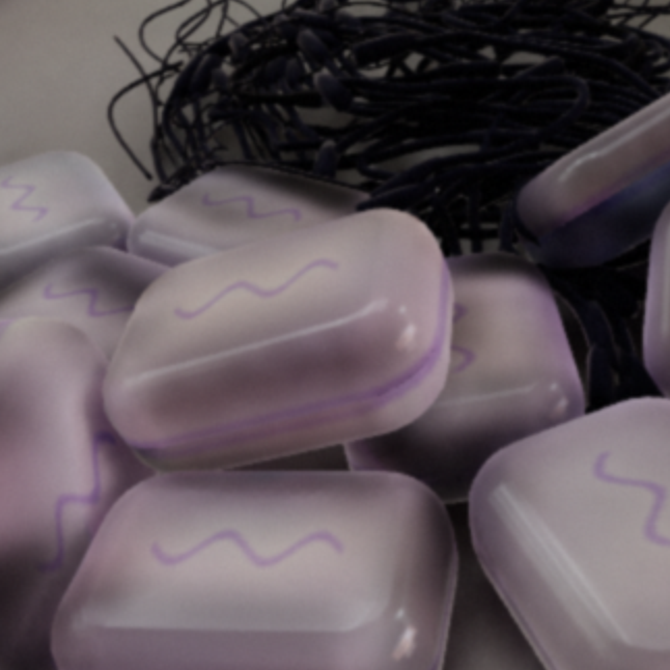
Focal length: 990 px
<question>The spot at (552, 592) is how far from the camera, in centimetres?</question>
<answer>13.9</answer>
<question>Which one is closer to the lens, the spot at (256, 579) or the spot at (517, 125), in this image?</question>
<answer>spot at (256, 579)</answer>
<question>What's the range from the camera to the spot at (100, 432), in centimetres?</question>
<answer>18.2</answer>
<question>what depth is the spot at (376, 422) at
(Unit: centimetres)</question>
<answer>16.5</answer>
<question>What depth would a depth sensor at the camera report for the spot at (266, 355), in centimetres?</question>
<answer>16.4</answer>
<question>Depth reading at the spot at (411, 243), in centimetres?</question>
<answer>17.6</answer>
